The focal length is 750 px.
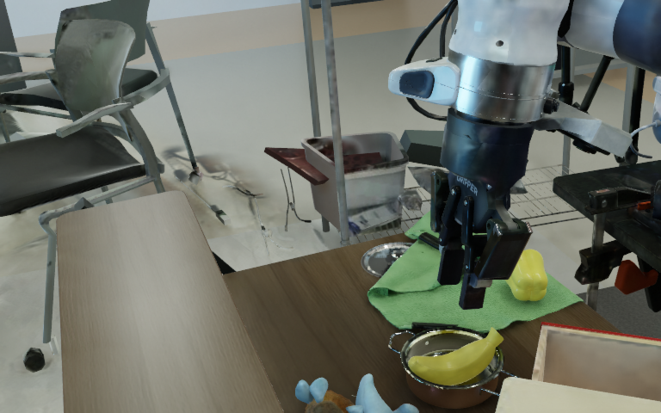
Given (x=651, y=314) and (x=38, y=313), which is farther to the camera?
(x=38, y=313)

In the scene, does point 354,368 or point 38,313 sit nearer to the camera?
point 354,368

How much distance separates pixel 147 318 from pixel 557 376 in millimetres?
362

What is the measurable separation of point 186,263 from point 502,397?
0.335 meters

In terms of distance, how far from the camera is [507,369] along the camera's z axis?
2.468ft

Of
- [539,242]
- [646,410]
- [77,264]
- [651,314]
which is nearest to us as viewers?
[646,410]

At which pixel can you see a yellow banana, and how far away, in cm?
[460, 371], 72.1 cm

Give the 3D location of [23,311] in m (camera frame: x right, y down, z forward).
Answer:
(-0.941, 0.321, 2.294)

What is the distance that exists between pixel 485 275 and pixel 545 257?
179.5cm

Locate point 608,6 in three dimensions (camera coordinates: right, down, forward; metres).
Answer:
(0.215, -0.155, 0.578)

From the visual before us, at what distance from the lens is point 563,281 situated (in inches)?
86.86

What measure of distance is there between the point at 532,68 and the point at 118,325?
1.325 ft

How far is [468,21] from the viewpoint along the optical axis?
59.0cm

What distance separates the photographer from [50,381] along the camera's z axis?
1956 mm

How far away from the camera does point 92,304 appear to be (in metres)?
0.679

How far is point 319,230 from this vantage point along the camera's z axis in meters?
2.642

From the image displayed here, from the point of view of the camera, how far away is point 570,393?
0.548 m

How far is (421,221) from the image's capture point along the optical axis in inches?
39.97
